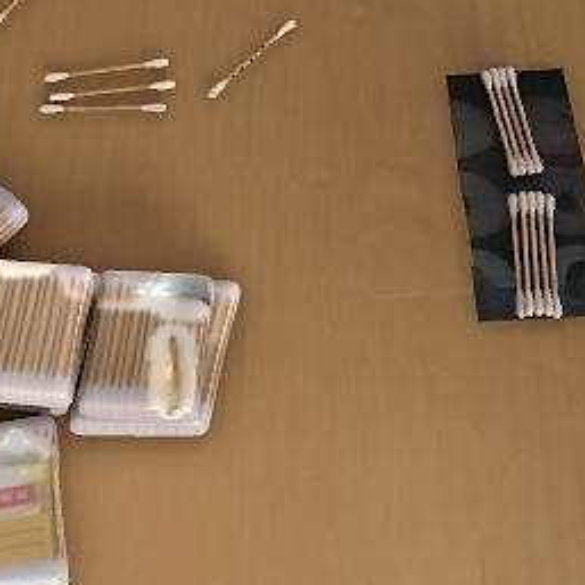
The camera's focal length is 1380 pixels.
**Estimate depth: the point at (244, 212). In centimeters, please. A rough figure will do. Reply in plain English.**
The point at (244, 212) sits about 70 centimetres away.

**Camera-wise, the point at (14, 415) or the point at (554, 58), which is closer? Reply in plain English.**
The point at (14, 415) is nearer the lens.

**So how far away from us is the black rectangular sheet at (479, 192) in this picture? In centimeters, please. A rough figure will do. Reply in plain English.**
Somewhere near 69 centimetres.

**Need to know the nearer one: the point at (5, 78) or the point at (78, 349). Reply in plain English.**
I'd say the point at (78, 349).

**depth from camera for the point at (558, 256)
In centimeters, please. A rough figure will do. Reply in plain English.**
About 67 centimetres from the camera.

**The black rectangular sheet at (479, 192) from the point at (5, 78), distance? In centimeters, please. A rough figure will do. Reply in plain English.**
About 26 centimetres apart.

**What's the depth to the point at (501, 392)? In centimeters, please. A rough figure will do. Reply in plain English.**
The camera is 64 centimetres from the point at (501, 392).

